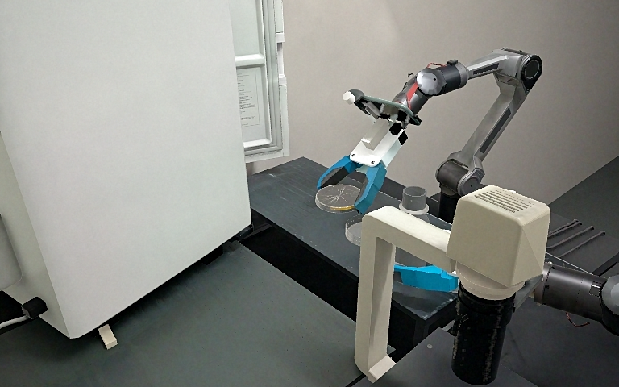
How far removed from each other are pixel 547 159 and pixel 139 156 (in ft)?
7.855

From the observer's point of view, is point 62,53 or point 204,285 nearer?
point 62,53

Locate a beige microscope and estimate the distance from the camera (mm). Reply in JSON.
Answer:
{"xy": [482, 230], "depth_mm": 434}

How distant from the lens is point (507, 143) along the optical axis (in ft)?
7.262

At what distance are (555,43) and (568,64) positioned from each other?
8.33 inches

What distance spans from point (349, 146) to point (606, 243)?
0.721m

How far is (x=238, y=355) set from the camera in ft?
2.224

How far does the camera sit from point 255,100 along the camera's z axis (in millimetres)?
1075

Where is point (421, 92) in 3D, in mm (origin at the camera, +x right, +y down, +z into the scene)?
(228, -205, 1019)

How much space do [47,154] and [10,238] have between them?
0.151m

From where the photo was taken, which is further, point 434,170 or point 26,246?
point 434,170

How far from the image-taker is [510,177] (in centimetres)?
235.0

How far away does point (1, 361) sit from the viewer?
0.680 meters

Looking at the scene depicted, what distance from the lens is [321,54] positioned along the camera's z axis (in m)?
1.333

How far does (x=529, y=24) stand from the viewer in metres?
1.993

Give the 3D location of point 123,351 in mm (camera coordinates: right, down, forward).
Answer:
(-255, 217, 691)

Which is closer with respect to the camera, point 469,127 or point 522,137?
point 469,127

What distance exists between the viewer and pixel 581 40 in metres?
2.362
